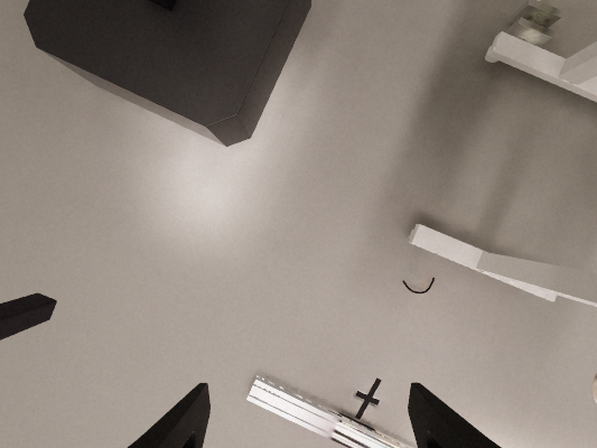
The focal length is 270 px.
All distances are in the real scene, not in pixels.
| direct distance the spot at (x=250, y=15)–the spot at (x=73, y=6) | 45.5 cm. |
| estimated depth of the spot at (x=145, y=34) | 70.9 cm. |
| depth to the spot at (x=233, y=11) | 70.8 cm. |
| measured depth of the spot at (x=73, y=6) | 70.7 cm. |
| the spot at (x=243, y=70) depth value | 71.2 cm. |
| measured depth of the spot at (x=226, y=30) | 70.9 cm. |
| the spot at (x=127, y=78) depth from viewpoint | 71.2 cm. |
